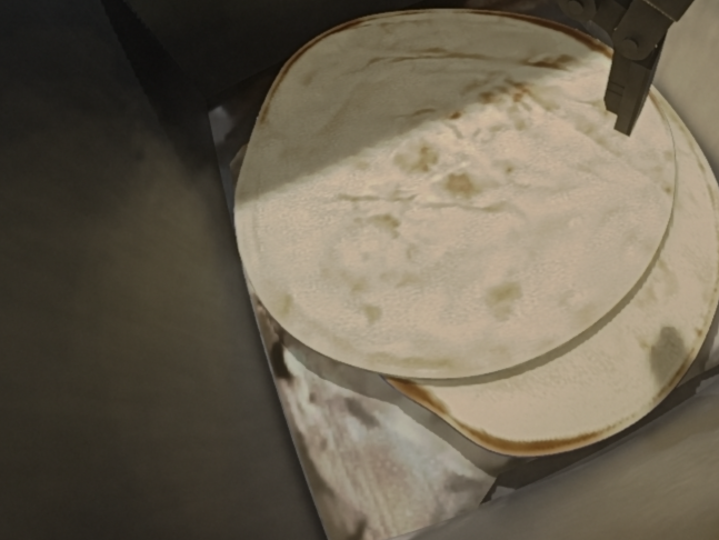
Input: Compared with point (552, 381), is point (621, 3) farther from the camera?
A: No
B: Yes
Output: A
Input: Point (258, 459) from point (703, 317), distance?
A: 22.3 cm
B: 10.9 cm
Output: A
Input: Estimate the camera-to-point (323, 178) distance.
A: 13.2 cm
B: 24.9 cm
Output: B
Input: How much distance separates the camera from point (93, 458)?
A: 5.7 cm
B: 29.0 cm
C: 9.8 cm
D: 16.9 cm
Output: C
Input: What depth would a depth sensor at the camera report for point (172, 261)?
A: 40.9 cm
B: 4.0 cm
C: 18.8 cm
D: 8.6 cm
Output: C
